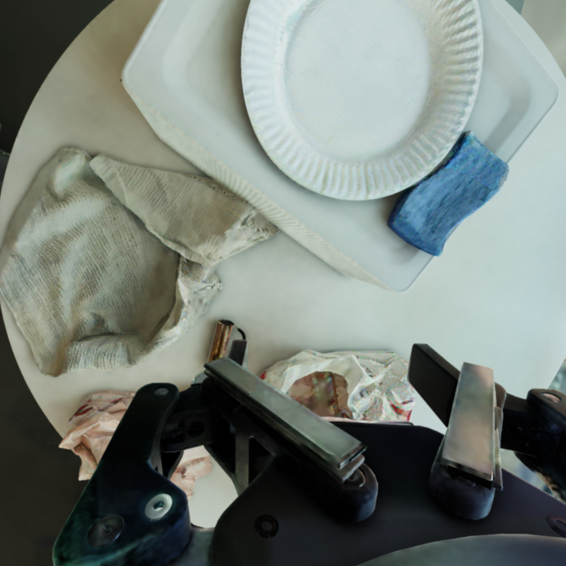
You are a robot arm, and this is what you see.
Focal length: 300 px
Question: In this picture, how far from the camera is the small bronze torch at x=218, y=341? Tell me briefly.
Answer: The estimated depth of the small bronze torch at x=218, y=341 from the camera is 465 mm.

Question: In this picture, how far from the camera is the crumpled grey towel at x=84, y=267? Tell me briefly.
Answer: The estimated depth of the crumpled grey towel at x=84, y=267 from the camera is 425 mm.

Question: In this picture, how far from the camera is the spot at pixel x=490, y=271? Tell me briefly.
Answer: The estimated depth of the spot at pixel x=490, y=271 from the camera is 540 mm.

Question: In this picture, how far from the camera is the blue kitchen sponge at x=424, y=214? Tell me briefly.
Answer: The estimated depth of the blue kitchen sponge at x=424, y=214 from the camera is 313 mm.

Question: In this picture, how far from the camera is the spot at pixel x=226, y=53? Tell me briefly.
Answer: The estimated depth of the spot at pixel x=226, y=53 from the camera is 269 mm.

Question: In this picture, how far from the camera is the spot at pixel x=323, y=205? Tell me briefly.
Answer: The estimated depth of the spot at pixel x=323, y=205 from the camera is 310 mm.

